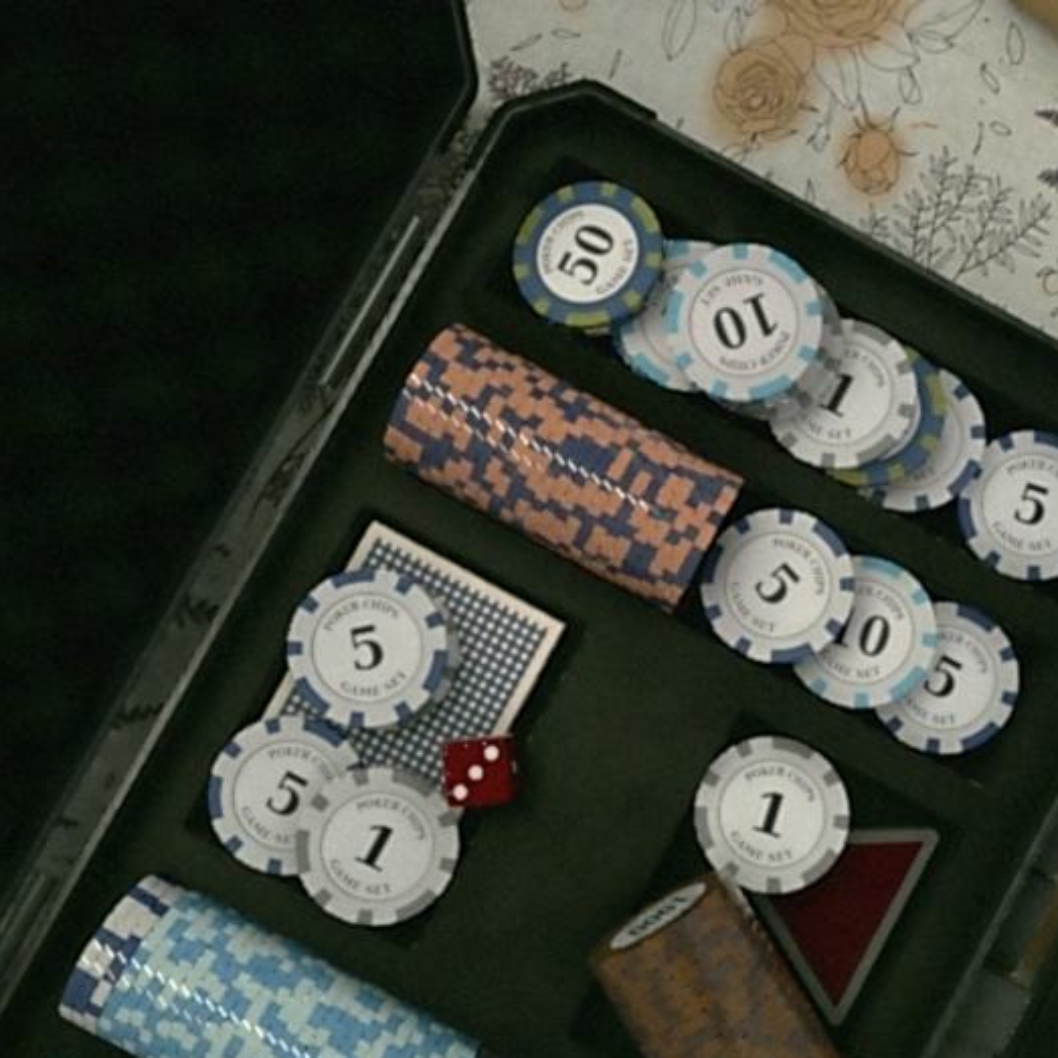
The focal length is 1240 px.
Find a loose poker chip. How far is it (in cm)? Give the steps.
Location: (715, 314)
Edge pixels: (744, 245), (744, 402)
Span in the image = 402 − 245 = 157 px
Physical span ≈ 4.0 cm
Distance from the camera = focal length × physical span / span in the image = 1240 × 4.0 / 157 = 31.6 cm
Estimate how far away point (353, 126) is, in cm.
30.4
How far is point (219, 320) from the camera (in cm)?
29.9
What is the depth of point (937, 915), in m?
0.316
